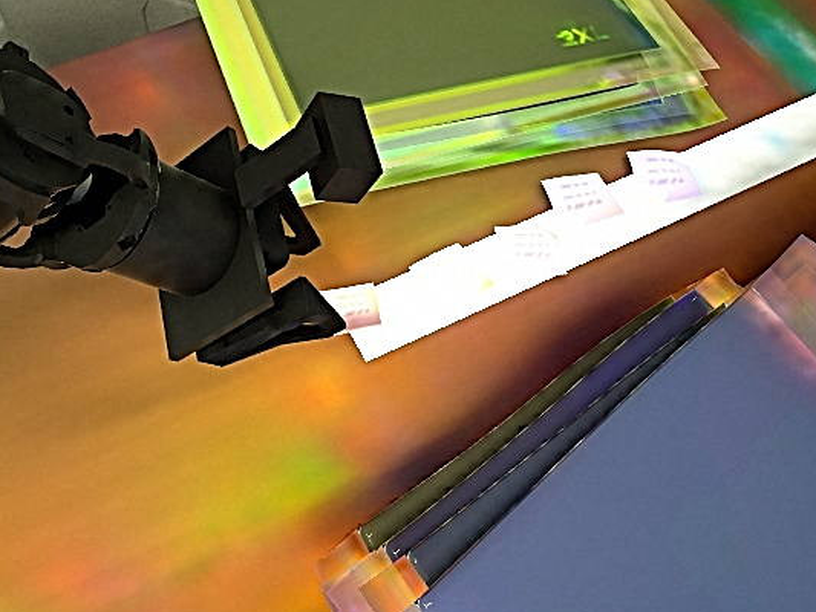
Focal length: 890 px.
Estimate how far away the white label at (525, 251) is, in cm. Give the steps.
Actual size ≈ 4.3 cm
Endpoints: (499, 251), (561, 251)
Size in the image = 561 - 499 = 62 px
Distance from the camera = focal length · actual size / size in the image = 890 · 4.3 / 62 = 61.7 cm
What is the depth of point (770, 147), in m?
0.644
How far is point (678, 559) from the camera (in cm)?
43.1
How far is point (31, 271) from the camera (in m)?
0.604
